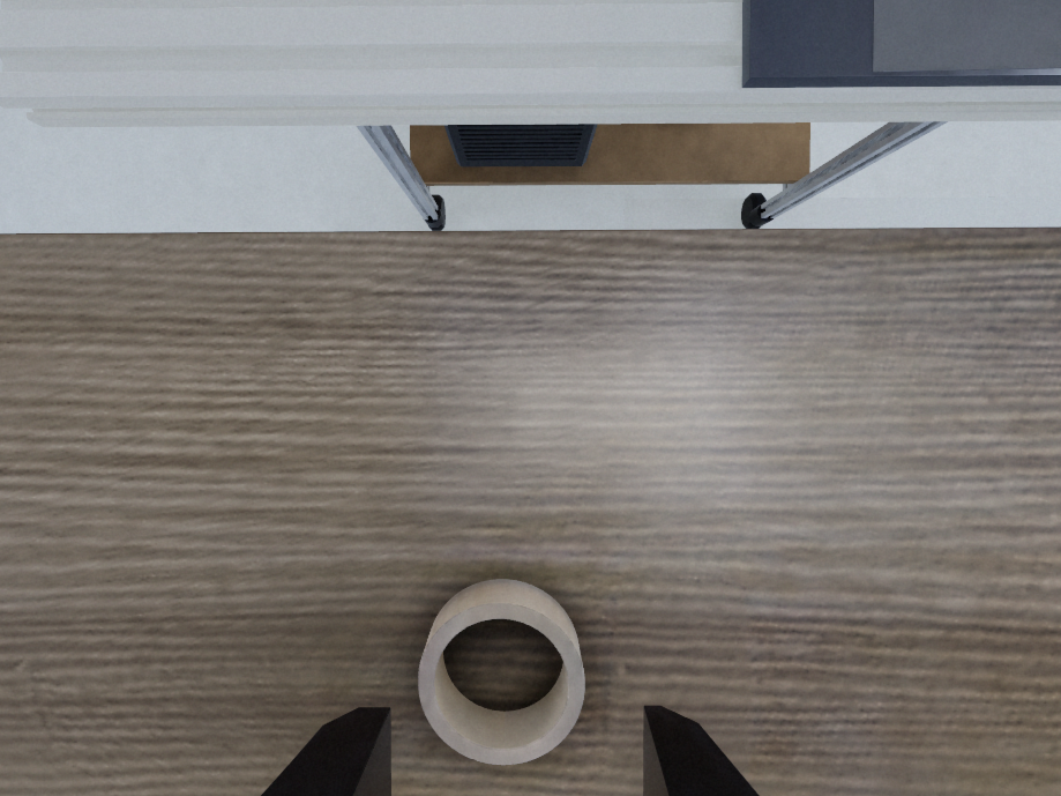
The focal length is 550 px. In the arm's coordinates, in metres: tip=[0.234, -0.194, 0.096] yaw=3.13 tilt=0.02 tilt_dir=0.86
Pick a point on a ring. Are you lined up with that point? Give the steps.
Ring: pixel (461, 722)
Spot straight below the gripper: (517, 655)
Offset right in the picture ≈ -0.014 m
Offset up in the picture ≈ -0.011 m
Picture right, in the arm's axes = (cos(yaw), sin(yaw)) = (cos(3.13), sin(3.13)) = (-1.000, 0.012)
Picture up, in the arm's axes = (-sin(yaw), cos(yaw)) = (-0.012, -1.000)
Move = offset right * picture right + offset up * picture up = -0.014 * (-1.000, 0.012) + (-0.011) * (-0.012, -1.000) = (0.014, 0.011) m
New position = tip + move = (0.234, -0.194) + (0.014, 0.011) = (0.248, -0.183) m
Distance to move = sqrt(0.014^2 + 0.011^2) = 0.018 m
Lined up (within 0.02 m)? 0.018 < 0.02, so yes
